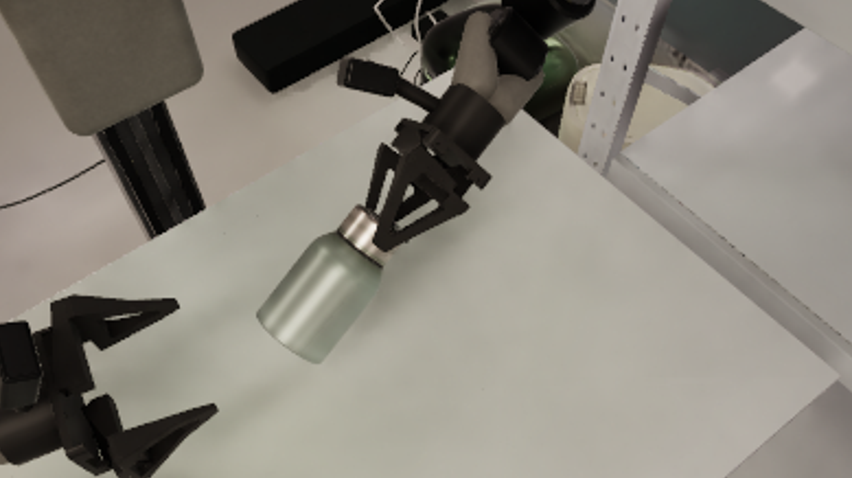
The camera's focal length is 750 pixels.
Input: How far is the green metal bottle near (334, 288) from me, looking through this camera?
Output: 61.0 centimeters
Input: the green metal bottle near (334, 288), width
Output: 9.8 centimeters
